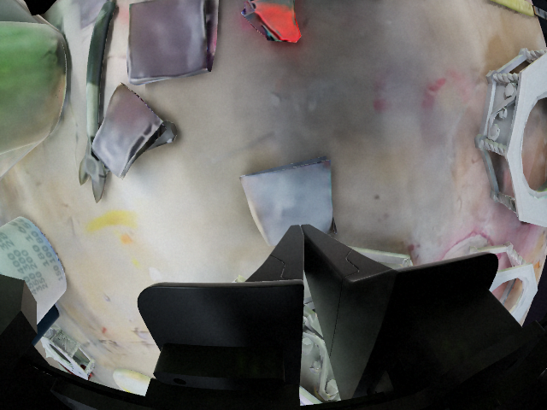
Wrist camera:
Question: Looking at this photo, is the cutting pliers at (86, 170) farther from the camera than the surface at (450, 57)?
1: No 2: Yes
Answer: 2

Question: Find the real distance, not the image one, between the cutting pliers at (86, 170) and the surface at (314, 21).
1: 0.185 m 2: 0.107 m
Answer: 1

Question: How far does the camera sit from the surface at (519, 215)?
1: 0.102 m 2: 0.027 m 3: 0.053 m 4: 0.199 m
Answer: 1

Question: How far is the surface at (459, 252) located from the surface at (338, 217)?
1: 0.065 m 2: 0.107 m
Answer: 2

